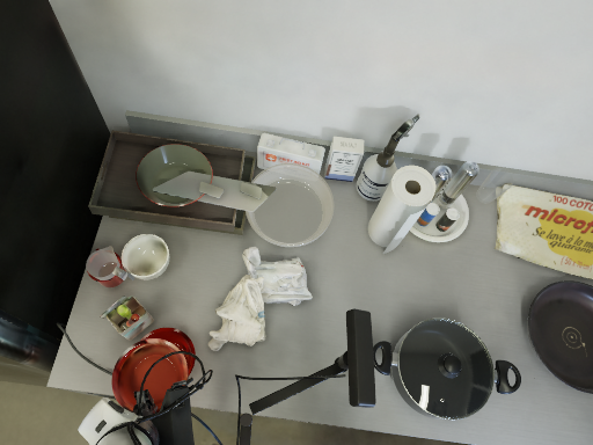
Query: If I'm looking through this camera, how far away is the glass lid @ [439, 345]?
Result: 1.2 m
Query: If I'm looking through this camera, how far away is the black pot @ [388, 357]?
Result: 1.2 m
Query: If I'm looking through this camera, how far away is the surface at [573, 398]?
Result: 1.3 m
